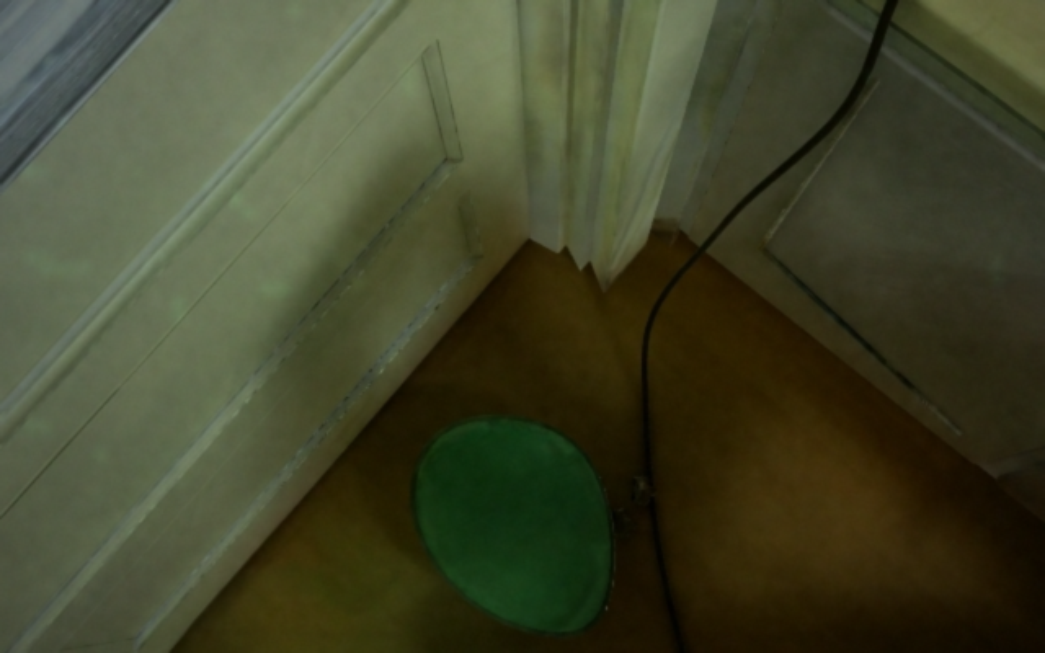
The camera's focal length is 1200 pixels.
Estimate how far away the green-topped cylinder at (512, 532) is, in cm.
144.0
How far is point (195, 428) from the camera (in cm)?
113.4
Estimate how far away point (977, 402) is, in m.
1.39
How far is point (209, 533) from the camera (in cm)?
144.0
